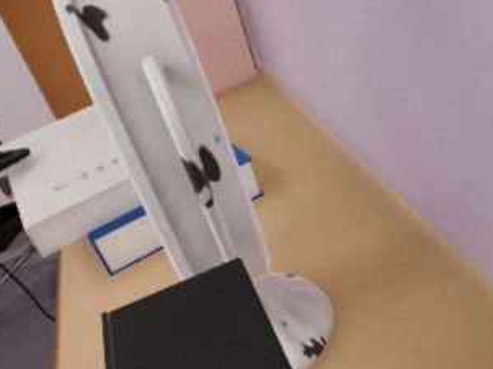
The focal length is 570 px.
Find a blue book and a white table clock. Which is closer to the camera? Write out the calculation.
Blue book: pixel (126, 234), depth: about 50.1 cm
White table clock: pixel (173, 149), depth: about 23.8 cm
Compare the depths: 23.8 < 50.1
Answer: white table clock
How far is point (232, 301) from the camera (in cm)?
15.3
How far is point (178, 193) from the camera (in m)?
0.25
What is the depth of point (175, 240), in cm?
25.5
